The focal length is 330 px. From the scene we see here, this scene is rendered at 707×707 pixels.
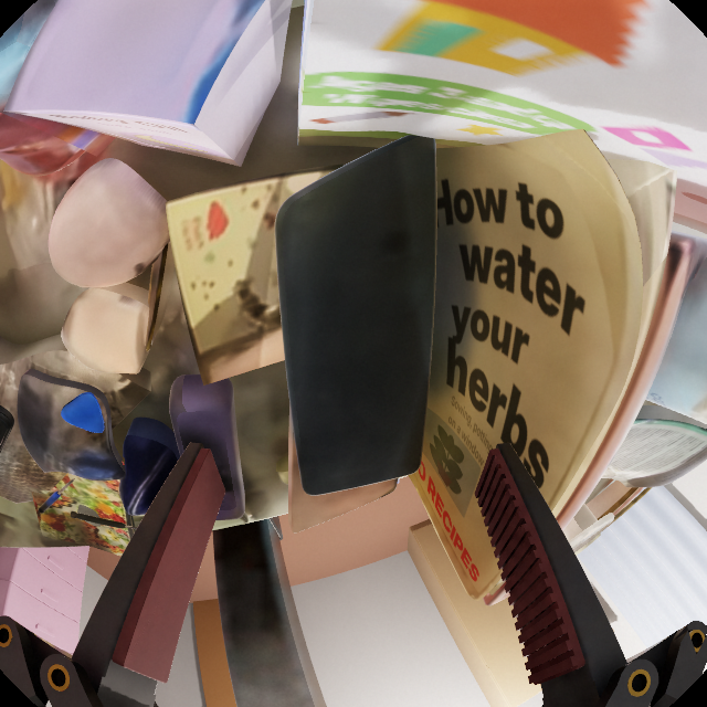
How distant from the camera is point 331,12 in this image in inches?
0.75

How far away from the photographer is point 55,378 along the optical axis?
4.50 inches

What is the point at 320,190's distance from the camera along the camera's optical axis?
0.309ft

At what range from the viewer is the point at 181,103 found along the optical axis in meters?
0.04

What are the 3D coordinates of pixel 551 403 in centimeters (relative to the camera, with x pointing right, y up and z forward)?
(6.7, -1.7, 9.6)

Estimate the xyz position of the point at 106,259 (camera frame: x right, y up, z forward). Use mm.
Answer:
(-100, 38, 102)

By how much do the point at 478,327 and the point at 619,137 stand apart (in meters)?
0.10

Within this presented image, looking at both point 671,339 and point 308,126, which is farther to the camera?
point 308,126

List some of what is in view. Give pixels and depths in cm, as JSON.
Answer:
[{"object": "dark blue-grey slab", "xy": [387, 242], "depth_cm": 10.9}]

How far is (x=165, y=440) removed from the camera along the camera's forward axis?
0.550 feet

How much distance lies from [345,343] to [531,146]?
0.299 ft

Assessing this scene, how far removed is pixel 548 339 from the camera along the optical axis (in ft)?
0.32

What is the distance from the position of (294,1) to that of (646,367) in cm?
20.7

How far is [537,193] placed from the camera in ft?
0.27

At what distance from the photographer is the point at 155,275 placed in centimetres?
12.3

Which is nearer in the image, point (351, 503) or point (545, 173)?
point (545, 173)

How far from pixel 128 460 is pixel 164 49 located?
7.66 inches

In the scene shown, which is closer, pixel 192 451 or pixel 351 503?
pixel 192 451
